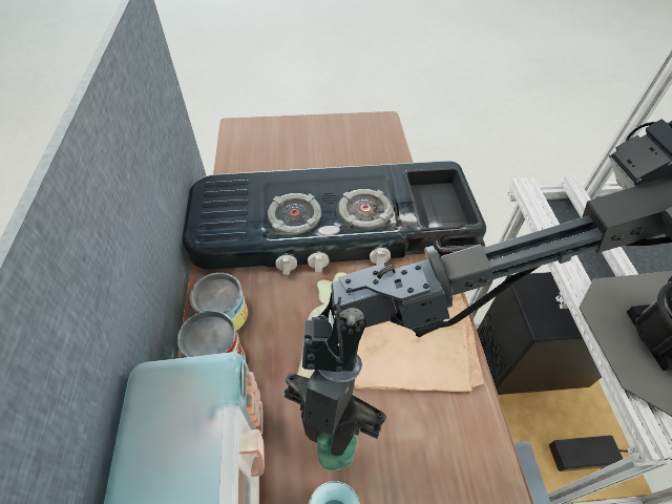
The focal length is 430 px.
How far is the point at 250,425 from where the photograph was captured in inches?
17.46

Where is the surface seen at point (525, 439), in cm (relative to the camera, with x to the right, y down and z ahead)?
(44.2, 43.7, 100.5)

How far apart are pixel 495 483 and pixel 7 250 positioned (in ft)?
1.674

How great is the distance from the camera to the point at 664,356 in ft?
1.765

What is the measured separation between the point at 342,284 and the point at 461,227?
1.205ft

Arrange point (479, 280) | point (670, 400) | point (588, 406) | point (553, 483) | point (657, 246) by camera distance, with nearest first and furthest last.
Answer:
point (479, 280) < point (670, 400) < point (657, 246) < point (553, 483) < point (588, 406)

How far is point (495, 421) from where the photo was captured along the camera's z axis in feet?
1.719

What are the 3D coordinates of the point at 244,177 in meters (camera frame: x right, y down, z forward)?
(-0.155, -0.125, 0.728)

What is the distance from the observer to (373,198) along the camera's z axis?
70.0 cm

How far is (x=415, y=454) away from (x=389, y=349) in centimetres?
13.1

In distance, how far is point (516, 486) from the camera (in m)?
0.480

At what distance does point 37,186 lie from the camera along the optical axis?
0.312m

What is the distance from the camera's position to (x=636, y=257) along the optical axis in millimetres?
719

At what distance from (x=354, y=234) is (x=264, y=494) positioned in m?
0.359

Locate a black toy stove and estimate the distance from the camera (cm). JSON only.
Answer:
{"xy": [422, 192], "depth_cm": 75.0}

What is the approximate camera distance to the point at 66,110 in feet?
1.213

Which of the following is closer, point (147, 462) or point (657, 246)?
point (147, 462)

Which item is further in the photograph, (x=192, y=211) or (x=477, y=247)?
(x=192, y=211)
